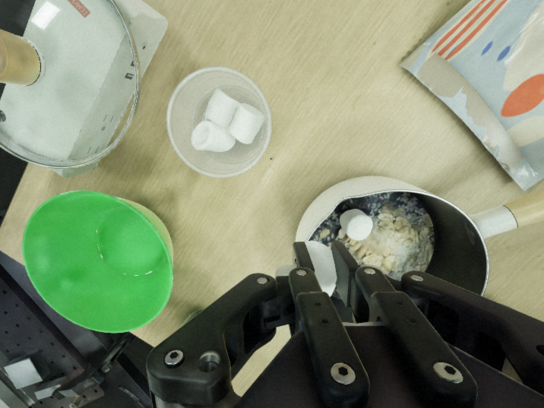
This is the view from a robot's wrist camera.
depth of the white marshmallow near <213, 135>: 0.255 metres
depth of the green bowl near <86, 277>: 0.315 metres
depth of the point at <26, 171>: 0.317 metres
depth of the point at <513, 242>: 0.303 metres
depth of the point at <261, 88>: 0.277 metres
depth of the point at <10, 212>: 0.333 metres
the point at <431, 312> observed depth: 0.119 metres
